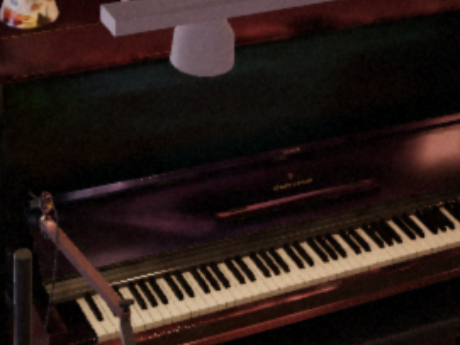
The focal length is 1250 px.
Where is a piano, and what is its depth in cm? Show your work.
Position in the image: (173, 214)
Opposite edges: (279, 149), (294, 222)
Size in the image = sqrt((294 - 279)^2 + (222 - 149)^2) = 75 px
Physical size ≈ 18.9 cm
Distance = focal length * physical size / size in the image = 1250 * 18.9 / 75 = 315.0 cm
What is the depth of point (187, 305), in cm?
295.2
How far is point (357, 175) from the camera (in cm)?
323.1
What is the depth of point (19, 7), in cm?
286.7
